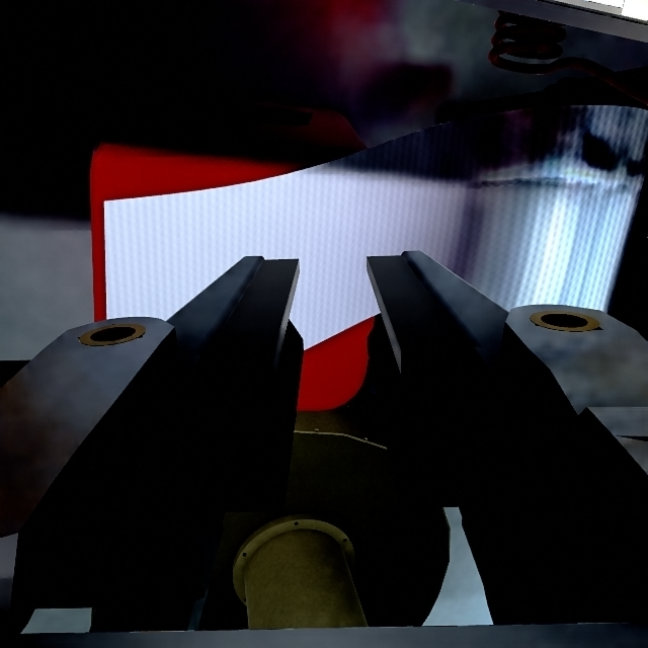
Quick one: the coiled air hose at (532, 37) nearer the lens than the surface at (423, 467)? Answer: no
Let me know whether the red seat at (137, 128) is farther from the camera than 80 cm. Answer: no
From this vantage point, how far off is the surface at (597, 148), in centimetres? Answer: 46.7 cm
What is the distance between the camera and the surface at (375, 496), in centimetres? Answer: 76.5 cm
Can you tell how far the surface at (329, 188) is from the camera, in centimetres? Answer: 48.5 cm
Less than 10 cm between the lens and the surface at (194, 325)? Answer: yes
